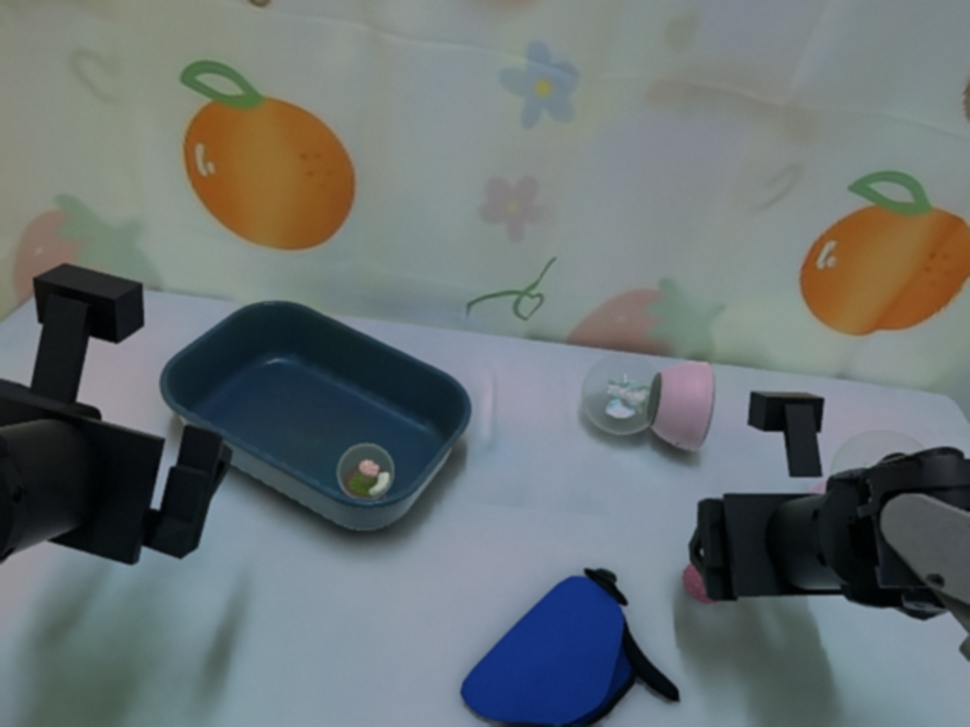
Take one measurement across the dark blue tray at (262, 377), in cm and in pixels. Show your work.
Actual span ≈ 16.4 cm
Edges: (266, 484), (354, 328)
Span in pixels = √((354 − 266)² + (484 − 328)²) = 179 px
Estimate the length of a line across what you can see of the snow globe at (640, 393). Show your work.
Actual span ≈ 11.9 cm
Edges: (583, 381), (713, 410)
Span in pixels = √((713 − 583)² + (410 − 381)²) = 133 px
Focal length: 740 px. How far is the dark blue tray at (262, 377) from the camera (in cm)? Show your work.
Depth = focal length × actual span ÷ span in pixels = 740 × 16.4 ÷ 179 = 67.8 cm
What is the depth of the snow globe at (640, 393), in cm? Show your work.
Depth = focal length × actual span ÷ span in pixels = 740 × 11.9 ÷ 133 = 66.2 cm
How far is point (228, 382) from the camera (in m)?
0.69
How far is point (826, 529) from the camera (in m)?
0.42
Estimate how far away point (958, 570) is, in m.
0.32
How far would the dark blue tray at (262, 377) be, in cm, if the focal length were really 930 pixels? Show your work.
Depth = focal length × actual span ÷ span in pixels = 930 × 16.4 ÷ 179 = 85.2 cm
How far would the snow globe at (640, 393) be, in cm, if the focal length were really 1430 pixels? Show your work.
Depth = focal length × actual span ÷ span in pixels = 1430 × 11.9 ÷ 133 = 127.9 cm
